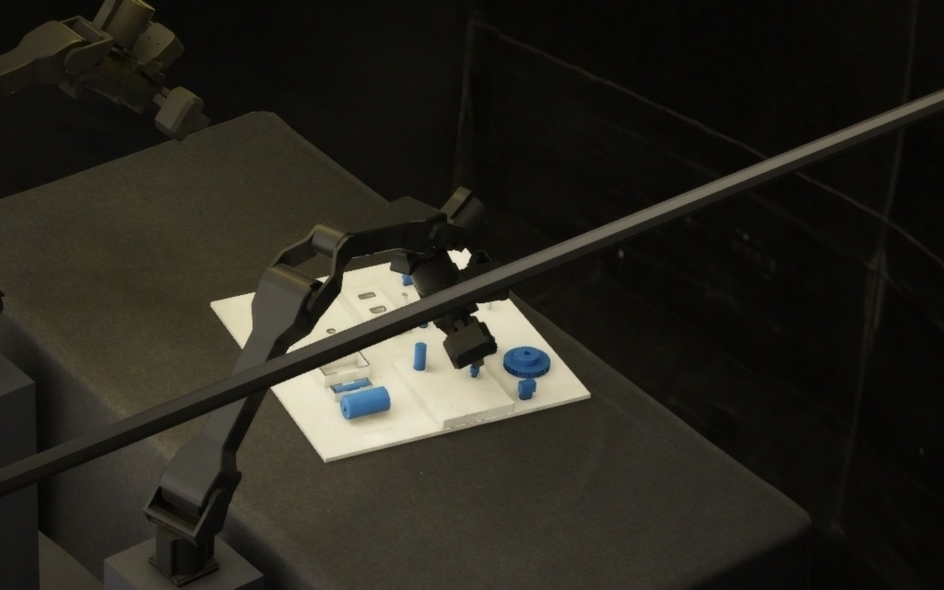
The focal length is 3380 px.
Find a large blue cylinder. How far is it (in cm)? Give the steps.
Position in the image: (373, 399)
Edges: (340, 409), (389, 397)
Apparent size = sqrt((389 - 340)^2 + (409 - 397)^2) = 50 px
True size ≈ 6.6 cm
Depth = focal length * true size / apparent size = 3380 * 6.6 / 50 = 446.2 cm
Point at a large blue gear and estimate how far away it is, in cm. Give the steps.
Position in the image: (539, 364)
Edges: (503, 362), (550, 362)
Apparent size = 550 - 503 = 47 px
True size ≈ 6.3 cm
Depth = focal length * true size / apparent size = 3380 * 6.3 / 47 = 453.1 cm
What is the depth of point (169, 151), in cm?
492.9
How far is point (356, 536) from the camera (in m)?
4.202
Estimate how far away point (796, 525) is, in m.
4.272
